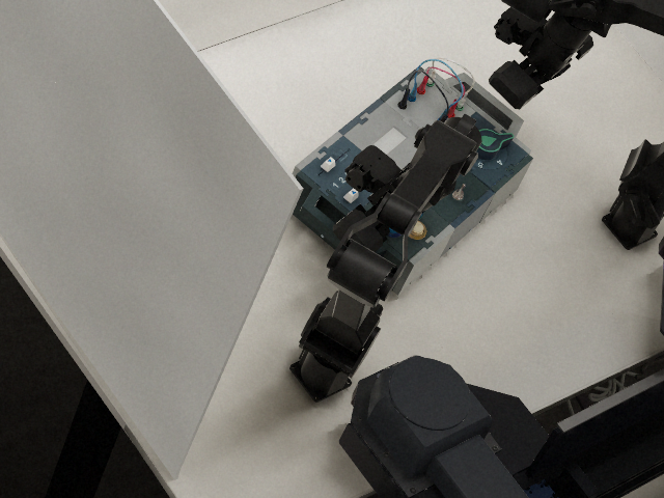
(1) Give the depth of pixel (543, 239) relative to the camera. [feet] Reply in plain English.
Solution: 11.7 feet from the camera.
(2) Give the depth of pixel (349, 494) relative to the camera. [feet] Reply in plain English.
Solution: 10.5 feet from the camera.
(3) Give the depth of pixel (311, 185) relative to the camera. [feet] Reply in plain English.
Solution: 11.1 feet from the camera.
